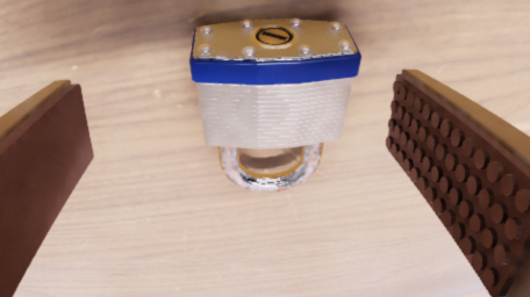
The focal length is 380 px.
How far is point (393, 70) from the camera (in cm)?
13.6
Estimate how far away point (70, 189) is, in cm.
7.7
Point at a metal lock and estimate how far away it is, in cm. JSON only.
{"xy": [266, 91], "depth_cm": 11.1}
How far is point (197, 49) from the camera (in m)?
0.109
